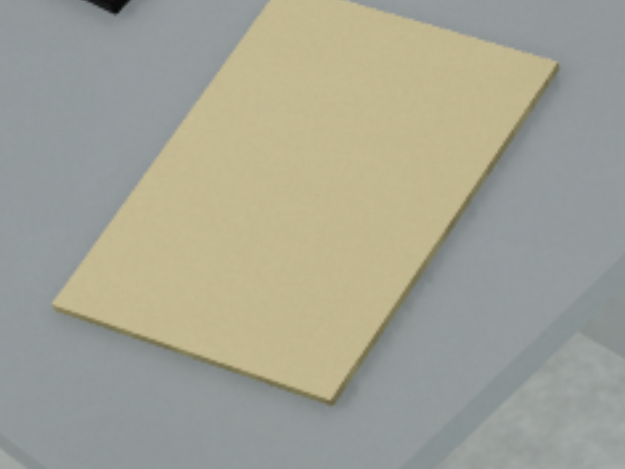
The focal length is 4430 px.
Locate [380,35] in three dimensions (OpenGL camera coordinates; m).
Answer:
(0.043, 0.126, -2.816)

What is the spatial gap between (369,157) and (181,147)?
0.127 meters

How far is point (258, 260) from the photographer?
272.3cm

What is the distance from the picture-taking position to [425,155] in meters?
2.743

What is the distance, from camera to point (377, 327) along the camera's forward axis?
8.744 ft

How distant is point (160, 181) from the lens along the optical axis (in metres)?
2.786

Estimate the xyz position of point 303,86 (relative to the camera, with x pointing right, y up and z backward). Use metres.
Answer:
(-0.006, 0.094, -2.806)

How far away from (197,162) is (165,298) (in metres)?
0.107

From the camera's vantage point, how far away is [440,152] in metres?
2.740

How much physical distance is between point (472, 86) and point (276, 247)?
0.538 ft

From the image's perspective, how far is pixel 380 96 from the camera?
2.783 meters

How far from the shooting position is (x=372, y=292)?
2.683m

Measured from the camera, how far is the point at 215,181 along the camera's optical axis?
2.774 metres

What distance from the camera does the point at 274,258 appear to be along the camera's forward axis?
8.928 feet

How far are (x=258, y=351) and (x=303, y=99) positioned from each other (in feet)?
0.654

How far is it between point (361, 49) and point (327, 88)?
0.037 metres

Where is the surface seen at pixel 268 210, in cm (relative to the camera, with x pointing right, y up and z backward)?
(-2.7, 1.5, -274.7)

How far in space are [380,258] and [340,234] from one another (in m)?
0.035
